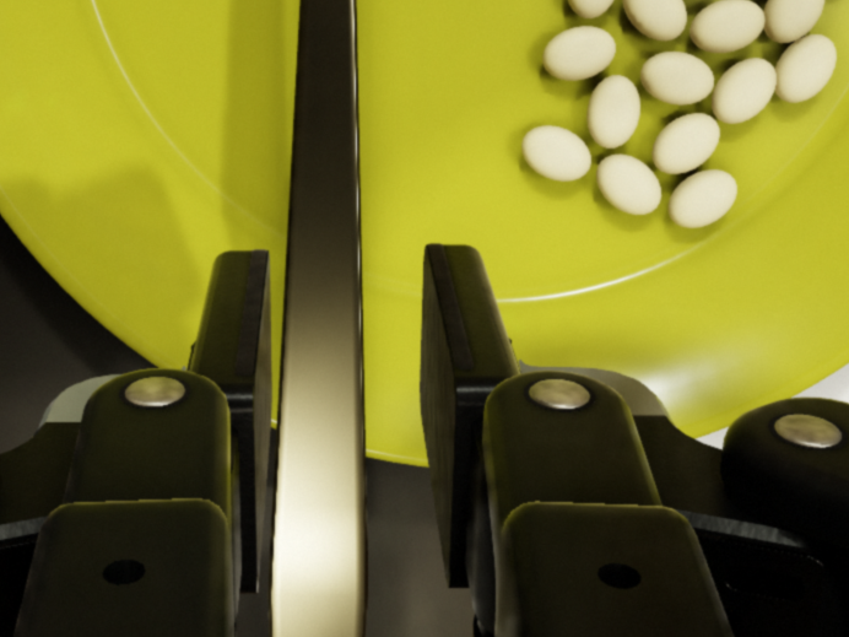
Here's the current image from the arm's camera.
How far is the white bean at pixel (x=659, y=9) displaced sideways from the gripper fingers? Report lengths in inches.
Looks like 2.0in to the right.
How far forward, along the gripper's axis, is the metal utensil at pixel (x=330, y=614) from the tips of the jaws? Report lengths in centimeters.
3.3cm or so.
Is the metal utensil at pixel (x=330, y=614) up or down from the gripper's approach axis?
Go down.
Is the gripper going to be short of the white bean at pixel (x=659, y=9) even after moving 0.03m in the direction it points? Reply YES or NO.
YES
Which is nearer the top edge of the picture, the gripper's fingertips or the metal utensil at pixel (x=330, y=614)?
The gripper's fingertips are closer to the top edge than the metal utensil at pixel (x=330, y=614).
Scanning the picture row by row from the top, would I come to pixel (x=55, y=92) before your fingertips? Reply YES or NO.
YES.
